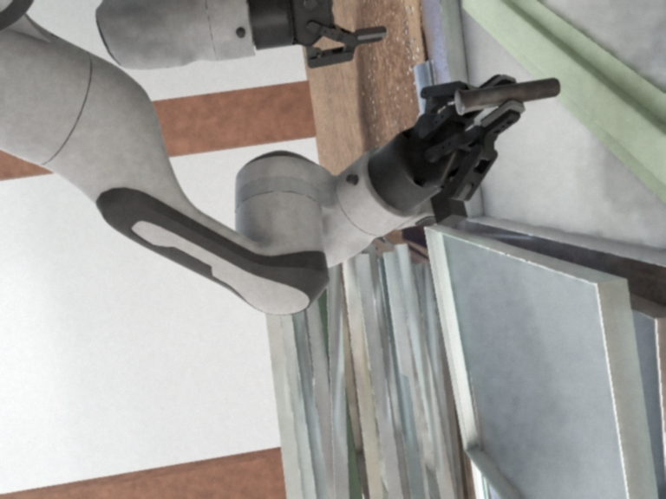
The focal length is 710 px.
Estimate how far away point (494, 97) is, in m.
0.645
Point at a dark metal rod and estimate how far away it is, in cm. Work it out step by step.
Pixel: (493, 99)
Opposite edges: (455, 102), (560, 89)
Size in the image = √((560 - 455)² + (102 - 89)²) = 106 px
True size ≈ 9.7 cm
Distance = focal length × true size / size in the image = 710 × 9.7 / 106 = 65.0 cm
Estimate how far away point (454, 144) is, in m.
0.683
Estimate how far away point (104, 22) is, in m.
0.816
